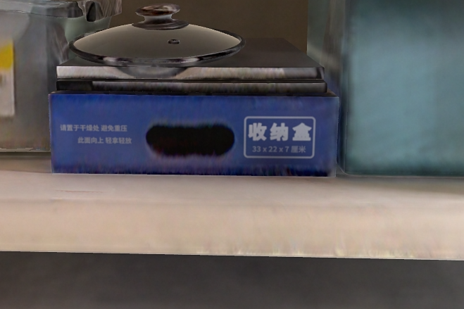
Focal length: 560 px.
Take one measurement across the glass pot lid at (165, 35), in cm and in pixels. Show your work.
True size ~ 15.1 cm
Endpoints: (79, 35), (240, 35)
Size in the image = 240 - 79 = 161 px
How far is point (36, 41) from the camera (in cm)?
46.1
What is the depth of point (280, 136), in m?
0.432
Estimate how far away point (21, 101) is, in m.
0.474
